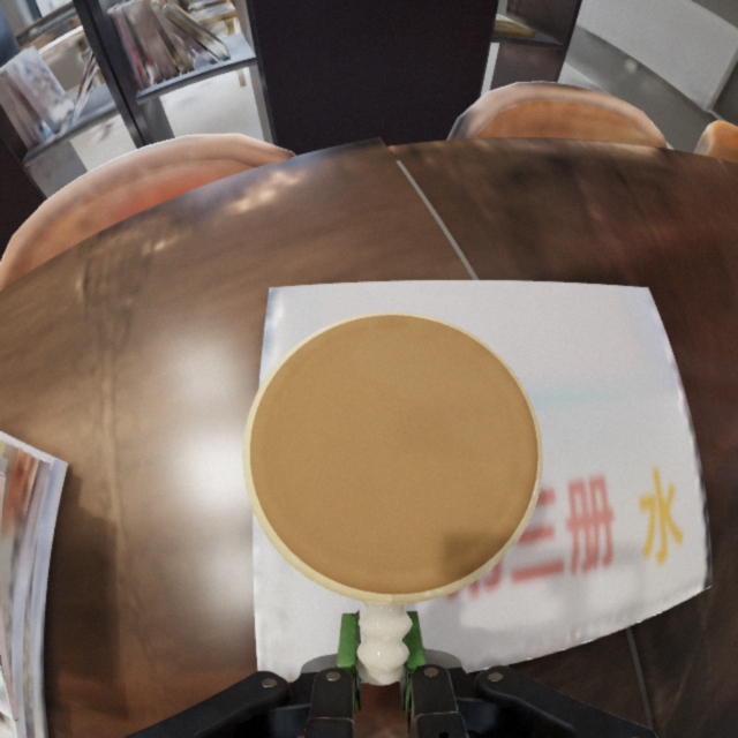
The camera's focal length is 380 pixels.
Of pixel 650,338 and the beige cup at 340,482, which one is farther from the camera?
Pixel 650,338.
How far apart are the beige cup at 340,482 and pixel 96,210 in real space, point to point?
About 18 inches.
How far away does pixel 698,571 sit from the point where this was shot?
About 6 inches.
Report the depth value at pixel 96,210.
About 13 inches.
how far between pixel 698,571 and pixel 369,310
About 11 inches.
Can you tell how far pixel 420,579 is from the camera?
About 3 inches.
